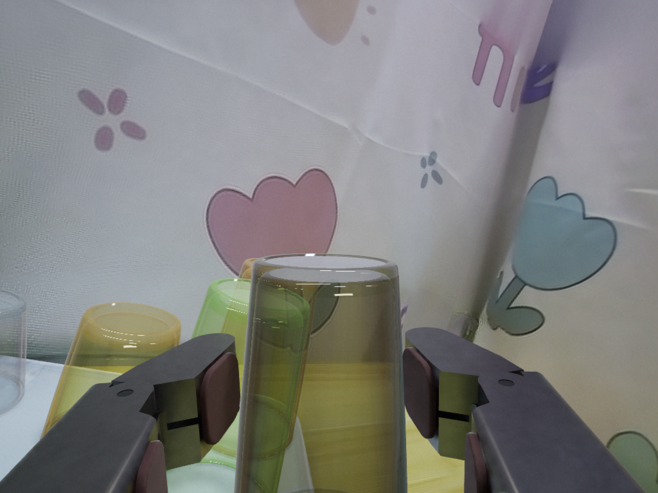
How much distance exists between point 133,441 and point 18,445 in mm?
230

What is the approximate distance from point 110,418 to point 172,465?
42 mm

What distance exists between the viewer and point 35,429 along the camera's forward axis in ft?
0.95

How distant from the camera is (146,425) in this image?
12.0 cm

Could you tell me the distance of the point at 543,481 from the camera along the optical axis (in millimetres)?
93

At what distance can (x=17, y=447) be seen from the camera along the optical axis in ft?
0.89

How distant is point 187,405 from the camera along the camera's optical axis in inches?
5.99

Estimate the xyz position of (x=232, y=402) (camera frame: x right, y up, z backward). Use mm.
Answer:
(-40, -65, -178)

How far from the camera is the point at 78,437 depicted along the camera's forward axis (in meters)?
0.12

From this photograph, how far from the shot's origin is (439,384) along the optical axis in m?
0.15

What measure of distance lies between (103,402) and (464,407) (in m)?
0.12

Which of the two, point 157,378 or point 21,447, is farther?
point 21,447

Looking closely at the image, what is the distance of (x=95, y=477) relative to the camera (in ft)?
0.32

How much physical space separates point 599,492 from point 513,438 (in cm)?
2.2

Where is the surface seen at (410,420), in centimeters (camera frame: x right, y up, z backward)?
(8.7, -18.6, -45.5)

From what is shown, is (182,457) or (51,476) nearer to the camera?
(51,476)

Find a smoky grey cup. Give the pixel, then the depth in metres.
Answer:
(349, 369), 0.159 metres

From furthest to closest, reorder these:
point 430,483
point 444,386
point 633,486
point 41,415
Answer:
point 430,483 → point 41,415 → point 444,386 → point 633,486
